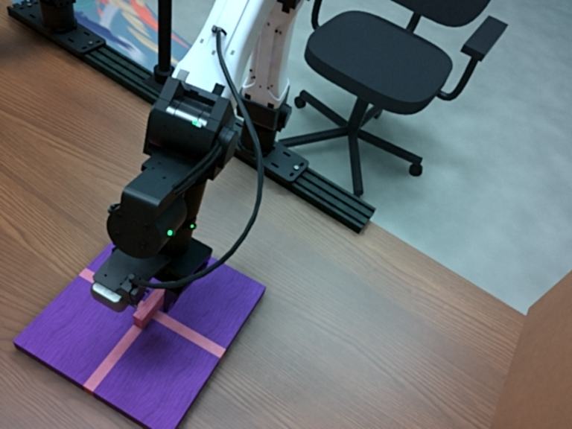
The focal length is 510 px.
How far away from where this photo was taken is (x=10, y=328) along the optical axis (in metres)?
0.66

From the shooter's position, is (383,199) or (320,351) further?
(383,199)

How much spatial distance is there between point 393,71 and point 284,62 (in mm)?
1086

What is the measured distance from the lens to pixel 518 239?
79.57 inches

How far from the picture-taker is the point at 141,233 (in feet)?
1.56

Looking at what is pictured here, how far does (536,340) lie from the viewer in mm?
728

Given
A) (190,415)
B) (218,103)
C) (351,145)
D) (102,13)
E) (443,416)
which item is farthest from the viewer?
(102,13)

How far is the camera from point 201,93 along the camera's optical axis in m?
0.55

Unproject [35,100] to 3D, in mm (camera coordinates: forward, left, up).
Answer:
(928, 458, 208)

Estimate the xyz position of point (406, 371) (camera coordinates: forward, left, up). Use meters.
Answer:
(0.731, -0.173, -0.226)

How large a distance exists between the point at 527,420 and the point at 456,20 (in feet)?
5.05

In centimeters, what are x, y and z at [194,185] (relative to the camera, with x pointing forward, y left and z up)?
(53.2, 9.6, 3.0)

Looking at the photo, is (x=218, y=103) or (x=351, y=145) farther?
(x=351, y=145)

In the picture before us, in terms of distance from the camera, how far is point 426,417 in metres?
0.69

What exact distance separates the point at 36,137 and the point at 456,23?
148.7cm

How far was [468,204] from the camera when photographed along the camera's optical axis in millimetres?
2093

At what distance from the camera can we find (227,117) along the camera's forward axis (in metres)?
0.51

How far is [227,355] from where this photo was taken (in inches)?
27.26

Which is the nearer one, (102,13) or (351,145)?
(351,145)

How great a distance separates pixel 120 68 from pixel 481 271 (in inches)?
57.15

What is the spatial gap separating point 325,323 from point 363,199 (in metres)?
1.28

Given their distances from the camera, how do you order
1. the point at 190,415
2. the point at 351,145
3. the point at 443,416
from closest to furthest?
the point at 190,415 → the point at 443,416 → the point at 351,145

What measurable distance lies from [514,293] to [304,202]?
1267mm
